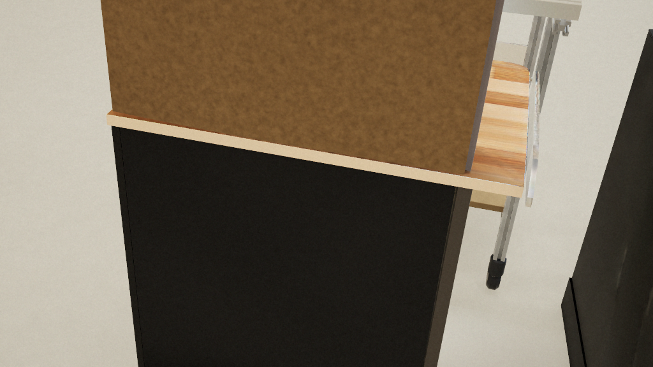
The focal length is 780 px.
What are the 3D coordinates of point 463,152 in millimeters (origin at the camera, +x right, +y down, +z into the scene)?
(120, -27, 686)

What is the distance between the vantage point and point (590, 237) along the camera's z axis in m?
1.239

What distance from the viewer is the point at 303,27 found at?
25.81 inches

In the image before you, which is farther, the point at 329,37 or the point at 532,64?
the point at 532,64

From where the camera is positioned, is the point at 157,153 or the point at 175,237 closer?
the point at 157,153

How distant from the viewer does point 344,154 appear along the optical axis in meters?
0.715

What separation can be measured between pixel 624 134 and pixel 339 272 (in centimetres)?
55.2

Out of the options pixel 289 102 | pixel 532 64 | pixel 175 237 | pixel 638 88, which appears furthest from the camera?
pixel 532 64

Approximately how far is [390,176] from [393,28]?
14.3cm

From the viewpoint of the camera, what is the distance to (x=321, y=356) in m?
0.866

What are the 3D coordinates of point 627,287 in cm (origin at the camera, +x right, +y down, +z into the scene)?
(39.1, 13.5, 101.4)

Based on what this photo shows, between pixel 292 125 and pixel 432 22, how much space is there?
16.1cm

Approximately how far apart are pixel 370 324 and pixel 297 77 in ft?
0.945

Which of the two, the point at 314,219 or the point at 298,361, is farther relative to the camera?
the point at 298,361

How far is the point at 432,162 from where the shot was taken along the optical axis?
699 mm

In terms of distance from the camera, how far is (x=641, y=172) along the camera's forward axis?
40.13 inches

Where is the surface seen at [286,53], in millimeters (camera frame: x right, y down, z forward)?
(-35, -112, 672)

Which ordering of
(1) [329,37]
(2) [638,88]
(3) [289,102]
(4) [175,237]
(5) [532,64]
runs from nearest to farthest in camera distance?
(1) [329,37], (3) [289,102], (4) [175,237], (2) [638,88], (5) [532,64]

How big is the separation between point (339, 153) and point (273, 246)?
0.453ft

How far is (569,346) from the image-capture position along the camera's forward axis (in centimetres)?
126.1

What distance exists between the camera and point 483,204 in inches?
51.44

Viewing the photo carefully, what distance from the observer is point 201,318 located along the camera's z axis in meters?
0.877

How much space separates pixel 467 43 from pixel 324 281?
0.980 ft
